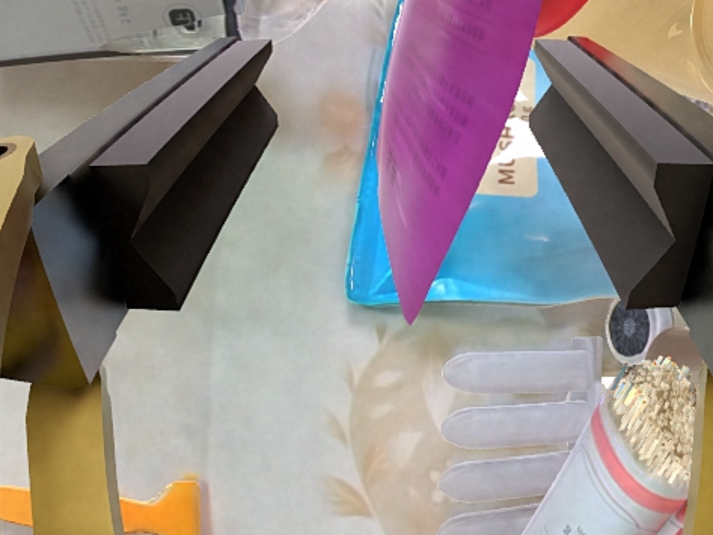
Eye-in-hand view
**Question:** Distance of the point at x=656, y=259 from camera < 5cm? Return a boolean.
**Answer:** false

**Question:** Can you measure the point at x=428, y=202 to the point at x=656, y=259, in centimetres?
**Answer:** roughly 14.7cm

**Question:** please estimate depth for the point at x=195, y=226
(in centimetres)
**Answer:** roughly 8.1cm

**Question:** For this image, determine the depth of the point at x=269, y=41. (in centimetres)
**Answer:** roughly 11.5cm

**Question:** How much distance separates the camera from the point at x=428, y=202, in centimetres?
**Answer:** roughly 20.8cm

